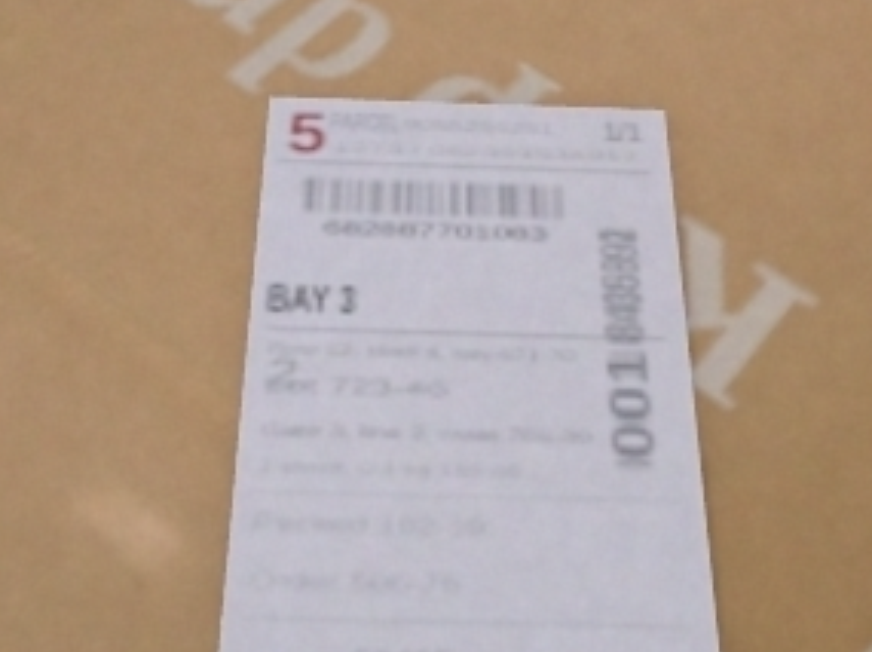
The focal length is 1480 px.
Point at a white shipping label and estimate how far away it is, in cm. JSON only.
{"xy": [567, 595], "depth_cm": 23.0}
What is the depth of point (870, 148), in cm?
28.6
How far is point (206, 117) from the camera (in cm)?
28.2
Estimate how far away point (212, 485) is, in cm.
23.9
